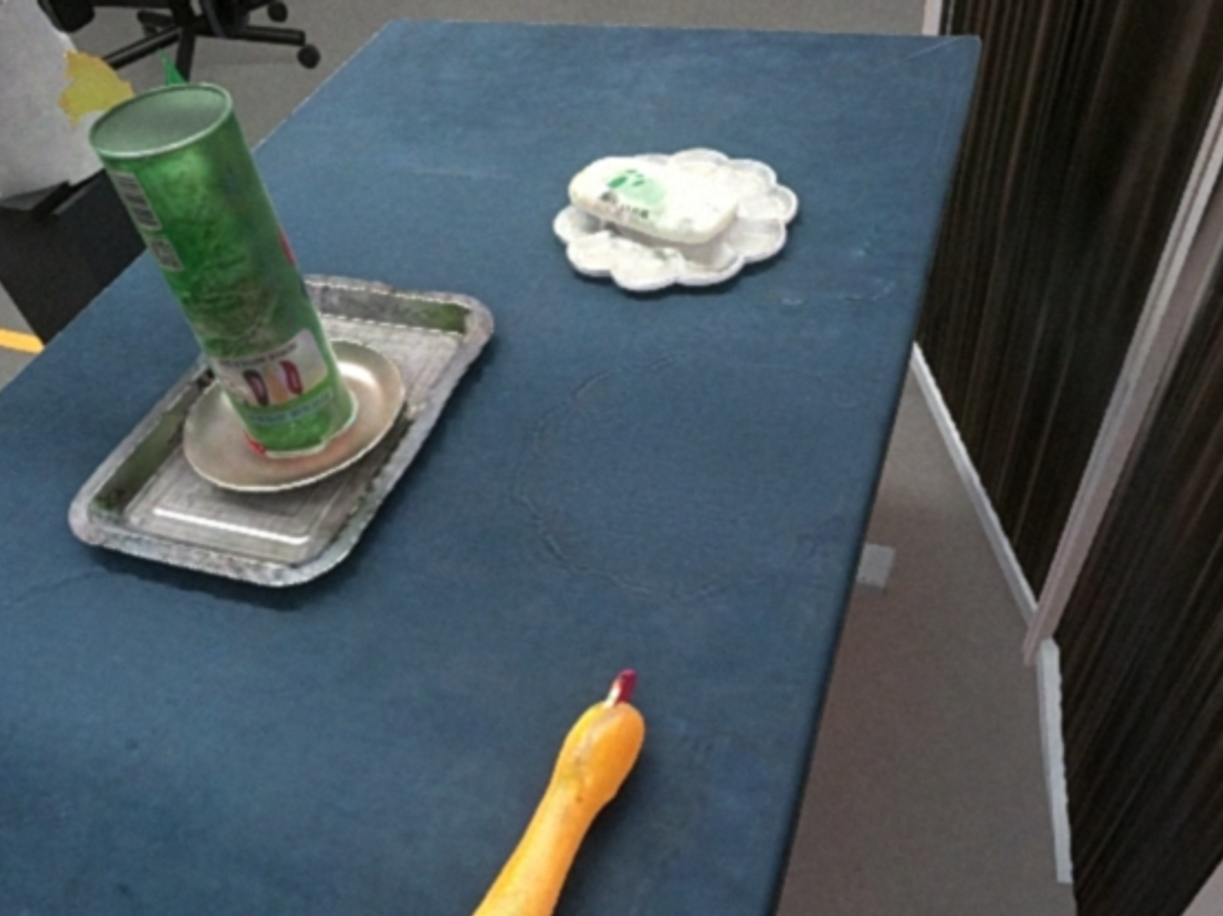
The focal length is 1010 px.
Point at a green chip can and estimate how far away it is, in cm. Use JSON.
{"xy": [251, 344], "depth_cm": 55.5}
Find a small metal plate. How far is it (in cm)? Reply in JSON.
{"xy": [217, 441], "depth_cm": 63.7}
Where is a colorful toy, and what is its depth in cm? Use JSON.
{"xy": [87, 89], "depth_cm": 63.2}
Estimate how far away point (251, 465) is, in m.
0.620
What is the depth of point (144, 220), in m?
0.500
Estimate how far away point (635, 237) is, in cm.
73.5
